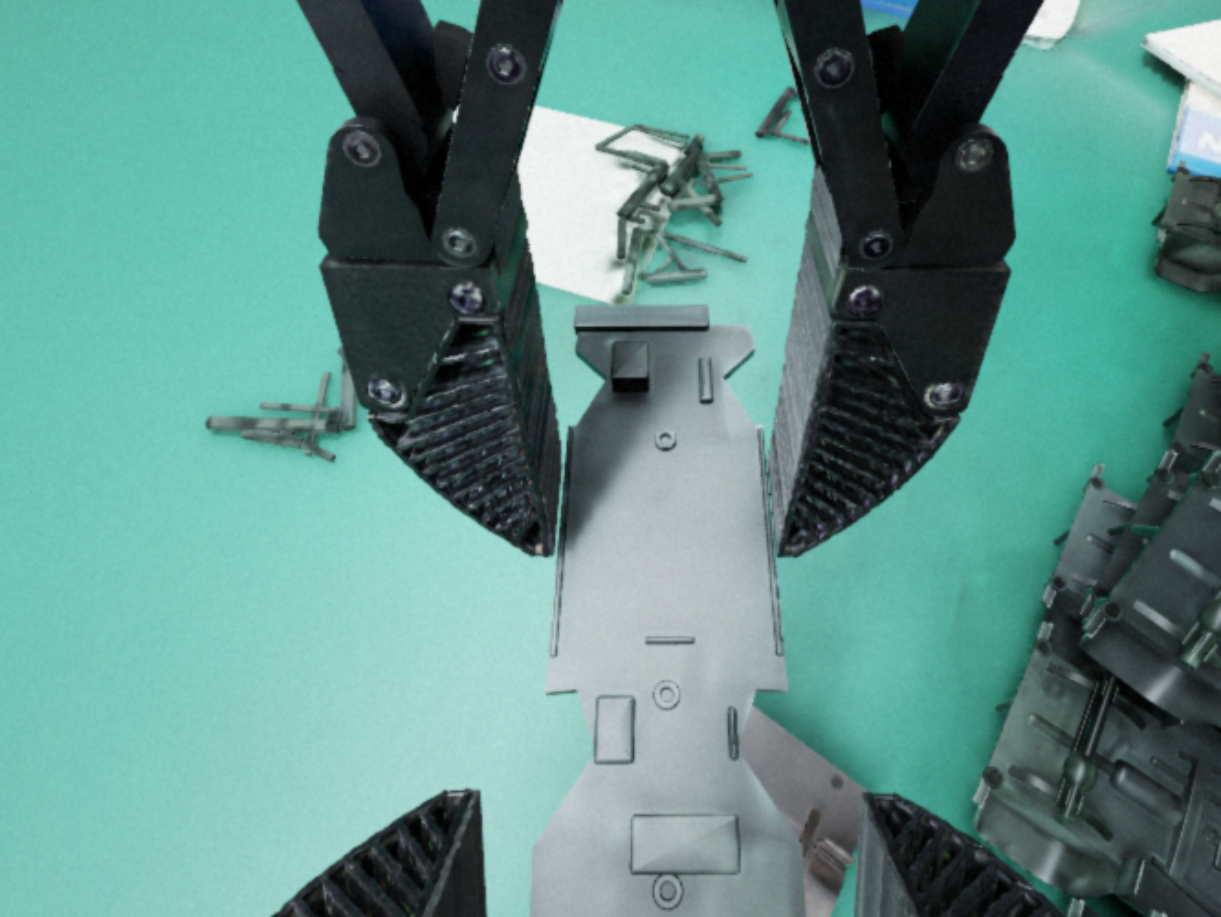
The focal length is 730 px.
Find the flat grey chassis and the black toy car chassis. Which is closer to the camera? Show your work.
Flat grey chassis: pixel (695, 886), depth ≈ 12.2 cm
Black toy car chassis: pixel (1214, 259), depth ≈ 38.9 cm
Comparison: 12.2 < 38.9
Closer to the camera: flat grey chassis
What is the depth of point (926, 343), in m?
0.112
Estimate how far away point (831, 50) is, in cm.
8.3
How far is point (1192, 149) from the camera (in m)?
0.447
